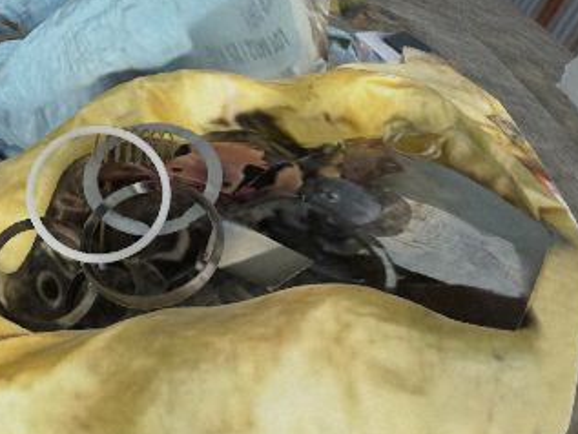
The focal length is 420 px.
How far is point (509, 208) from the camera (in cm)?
35.8
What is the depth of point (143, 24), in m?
0.291
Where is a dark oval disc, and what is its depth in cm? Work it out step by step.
Position in the image: (367, 208)
Endpoints: (300, 185), (379, 218)
Apparent span = √((379 - 300)² + (218 - 185)²) = 86 px
Actual span ≈ 5.8 cm
Distance from the camera = focal length · actual span / apparent span = 420 · 5.8 / 86 = 28.3 cm
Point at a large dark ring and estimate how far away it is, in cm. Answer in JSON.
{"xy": [95, 278], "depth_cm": 19.3}
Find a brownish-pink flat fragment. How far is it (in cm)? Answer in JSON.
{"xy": [243, 159], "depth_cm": 29.3}
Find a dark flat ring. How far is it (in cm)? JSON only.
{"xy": [4, 236], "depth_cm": 18.9}
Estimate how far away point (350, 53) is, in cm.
80.4
